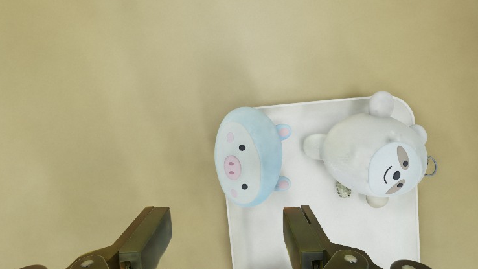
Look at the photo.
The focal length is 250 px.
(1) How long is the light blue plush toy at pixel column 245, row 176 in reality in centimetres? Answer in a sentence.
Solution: My estimate is 10.3 cm.
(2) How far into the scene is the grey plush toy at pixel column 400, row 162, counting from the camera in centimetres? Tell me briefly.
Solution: Roughly 22.1 cm.
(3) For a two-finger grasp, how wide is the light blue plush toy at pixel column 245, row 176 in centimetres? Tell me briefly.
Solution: roughly 6.9 cm
